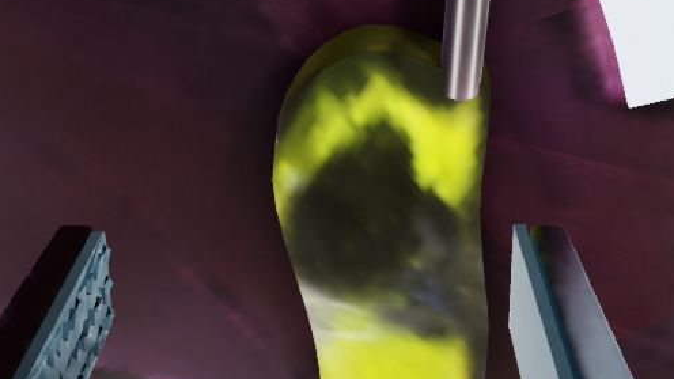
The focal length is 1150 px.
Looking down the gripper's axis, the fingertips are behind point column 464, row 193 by 31 millimetres.
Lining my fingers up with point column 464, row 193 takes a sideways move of 29 millimetres right.
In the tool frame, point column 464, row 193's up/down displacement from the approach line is 3 millimetres up.
